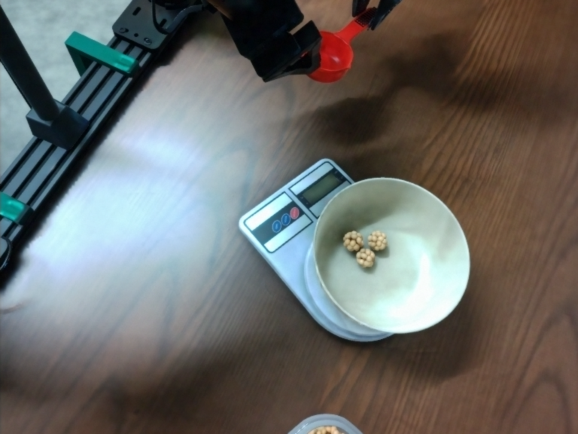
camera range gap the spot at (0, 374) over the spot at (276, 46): 68 mm
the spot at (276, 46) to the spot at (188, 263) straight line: 273 mm
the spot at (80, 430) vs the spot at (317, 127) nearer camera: the spot at (80, 430)
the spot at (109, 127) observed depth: 626 mm
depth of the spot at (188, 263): 577 mm
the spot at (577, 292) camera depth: 622 mm
